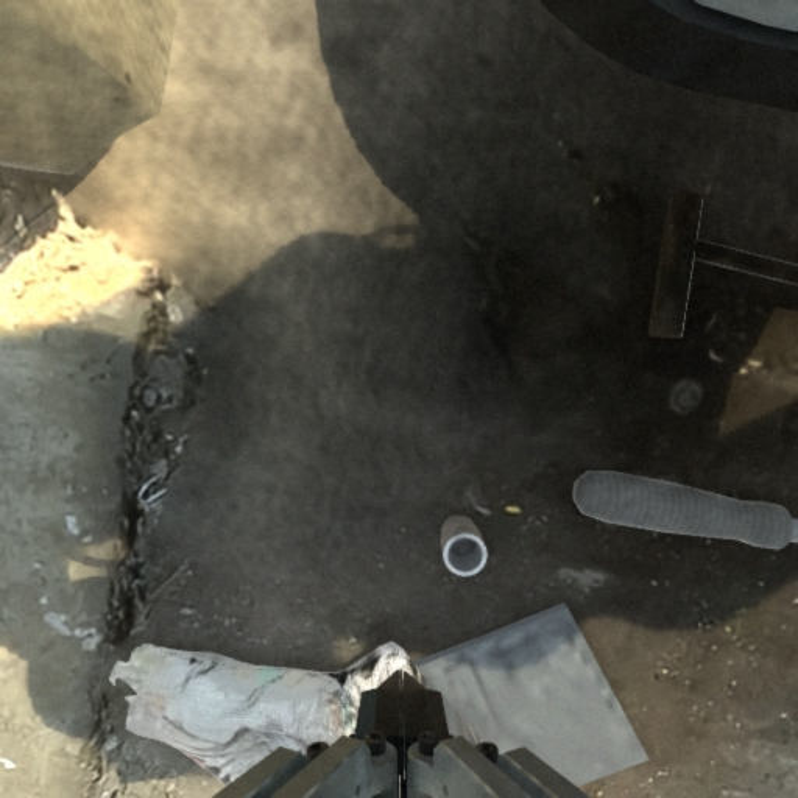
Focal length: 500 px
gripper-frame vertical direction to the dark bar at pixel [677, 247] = up
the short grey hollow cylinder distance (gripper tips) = 5.8 inches
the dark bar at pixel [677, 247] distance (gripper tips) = 11.2 inches
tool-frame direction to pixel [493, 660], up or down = down
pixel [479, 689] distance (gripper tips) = 7.7 inches
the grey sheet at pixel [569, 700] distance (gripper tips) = 8.8 inches
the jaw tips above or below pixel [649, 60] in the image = below
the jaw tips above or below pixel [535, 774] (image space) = above
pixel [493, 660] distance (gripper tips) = 7.4 inches
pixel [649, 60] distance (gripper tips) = 12.0 inches
